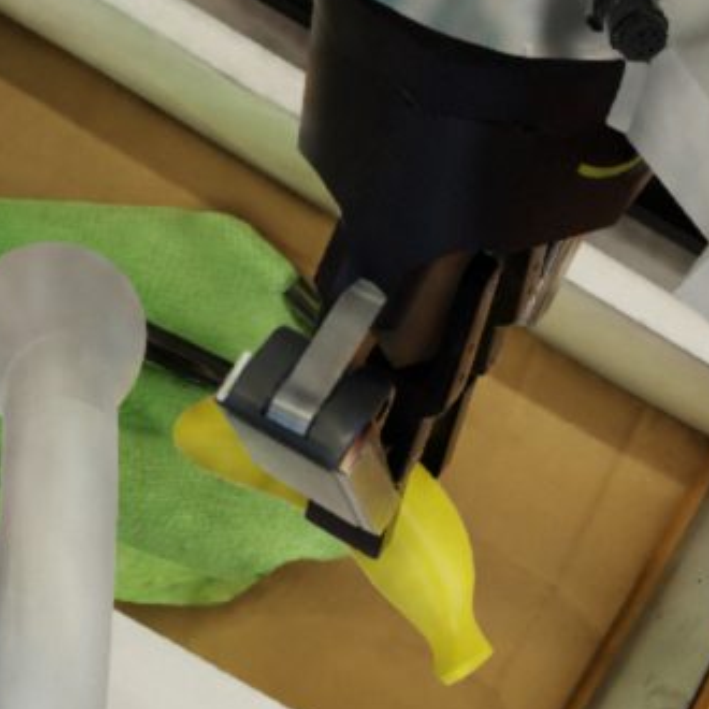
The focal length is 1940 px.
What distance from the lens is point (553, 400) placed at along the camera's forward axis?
2.086 feet

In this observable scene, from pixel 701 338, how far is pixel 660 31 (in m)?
0.271

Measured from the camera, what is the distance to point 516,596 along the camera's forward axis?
628 mm

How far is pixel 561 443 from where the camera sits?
0.634 m

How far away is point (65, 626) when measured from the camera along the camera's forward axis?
0.298 m

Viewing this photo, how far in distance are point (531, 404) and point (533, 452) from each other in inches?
0.60

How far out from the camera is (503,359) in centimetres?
63.5

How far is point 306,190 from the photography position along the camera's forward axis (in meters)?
0.617

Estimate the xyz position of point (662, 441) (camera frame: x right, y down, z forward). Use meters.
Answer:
(0.100, 0.028, 0.639)

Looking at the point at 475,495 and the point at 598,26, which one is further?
the point at 475,495

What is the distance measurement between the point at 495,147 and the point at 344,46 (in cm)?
3.3

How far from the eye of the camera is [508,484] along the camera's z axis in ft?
2.064

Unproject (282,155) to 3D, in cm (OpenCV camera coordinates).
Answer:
(-2.2, -6.1, 59.7)

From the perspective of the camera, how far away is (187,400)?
592mm

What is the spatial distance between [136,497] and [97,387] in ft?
0.762

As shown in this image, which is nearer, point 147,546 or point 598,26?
point 598,26
